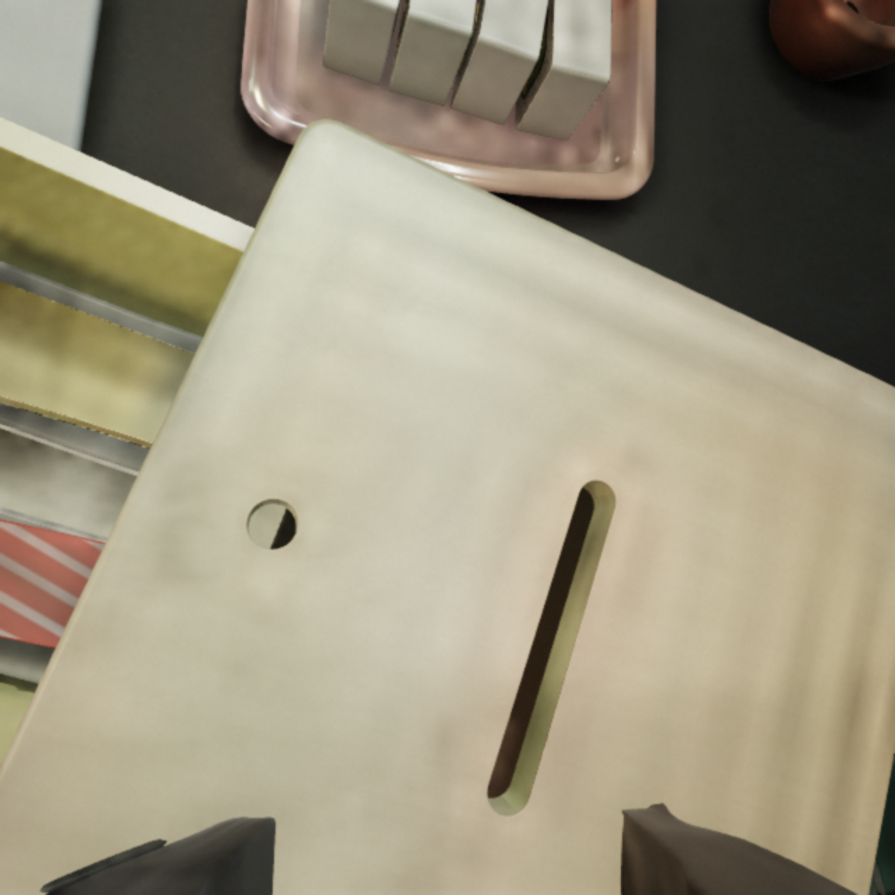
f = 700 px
In the left-right direction, the surface at 599,455 is displaced from the claw by three centimetres right.
Expressed in the hand's own frame, the displacement to the white block at 439,42 is zero centimetres left, fourteen centimetres up and seventeen centimetres forward.
In the gripper's forward direction, the gap from the tips to the surface at 818,162 measures twenty-five centimetres.
The Euclidean distance from the gripper fingertips to the surface at 561,564 is sixteen centimetres.
Aligning the TCP with the surface at 818,162 requires a shift to the right.
The remaining forward travel before the fingers are even with the surface at 599,455 is six centimetres.
